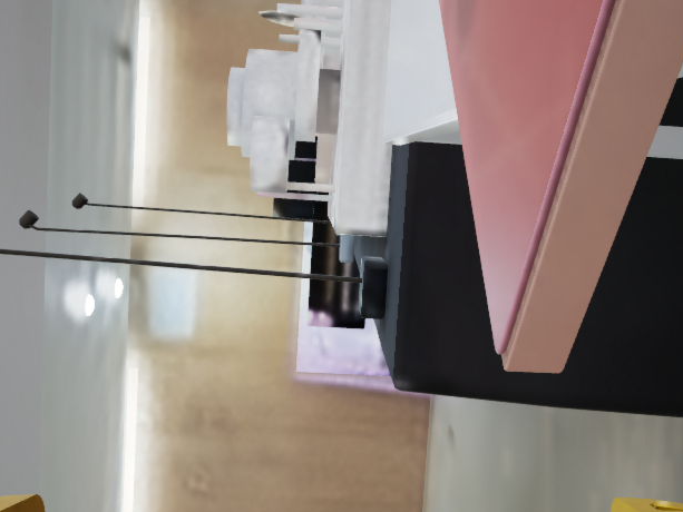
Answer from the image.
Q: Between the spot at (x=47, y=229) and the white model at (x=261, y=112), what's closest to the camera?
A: the white model at (x=261, y=112)
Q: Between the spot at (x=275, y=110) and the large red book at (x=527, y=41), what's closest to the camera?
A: the large red book at (x=527, y=41)
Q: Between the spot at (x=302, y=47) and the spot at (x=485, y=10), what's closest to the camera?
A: the spot at (x=485, y=10)
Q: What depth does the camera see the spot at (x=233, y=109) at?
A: 103.3 centimetres
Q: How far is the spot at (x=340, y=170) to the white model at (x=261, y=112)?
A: 16.0 centimetres
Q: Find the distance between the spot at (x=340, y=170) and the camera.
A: 91.5 centimetres
